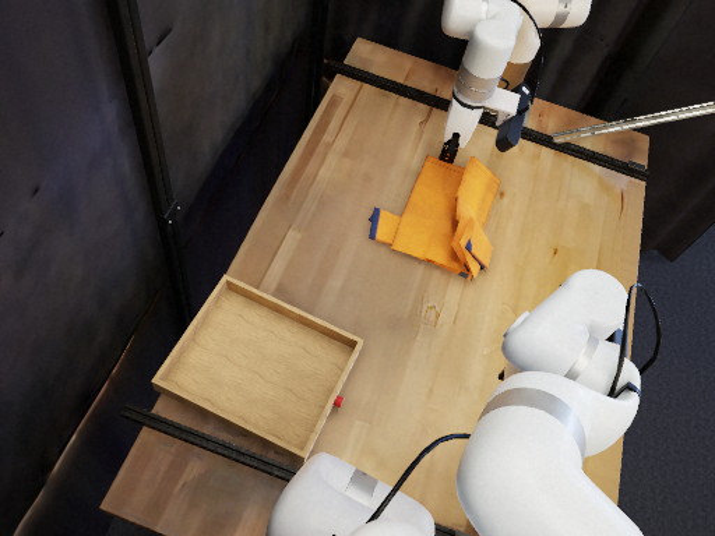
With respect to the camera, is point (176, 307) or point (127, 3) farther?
point (176, 307)

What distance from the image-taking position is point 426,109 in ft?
4.850

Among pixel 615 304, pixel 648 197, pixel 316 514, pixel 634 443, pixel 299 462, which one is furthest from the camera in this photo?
pixel 648 197

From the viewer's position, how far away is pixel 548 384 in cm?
53.7

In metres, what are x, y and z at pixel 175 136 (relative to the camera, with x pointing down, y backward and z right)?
(-0.251, -1.197, -0.347)

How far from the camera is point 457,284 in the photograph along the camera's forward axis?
123.8 cm

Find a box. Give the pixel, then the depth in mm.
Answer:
[263,352], 1103 mm

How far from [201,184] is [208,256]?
29.6cm

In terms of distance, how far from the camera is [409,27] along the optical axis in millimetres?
1777

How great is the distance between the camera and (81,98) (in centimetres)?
84.6

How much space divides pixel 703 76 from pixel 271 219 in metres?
1.289

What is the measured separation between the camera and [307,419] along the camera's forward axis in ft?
3.452

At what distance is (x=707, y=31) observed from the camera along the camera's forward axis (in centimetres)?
163.0

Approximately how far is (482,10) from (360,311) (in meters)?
0.585

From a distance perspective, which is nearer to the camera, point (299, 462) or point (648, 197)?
point (299, 462)

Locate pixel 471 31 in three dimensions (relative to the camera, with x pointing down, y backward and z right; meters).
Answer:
(-0.427, -1.135, 0.206)

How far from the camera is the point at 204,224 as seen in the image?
1.549 metres

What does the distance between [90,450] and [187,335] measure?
0.471 metres
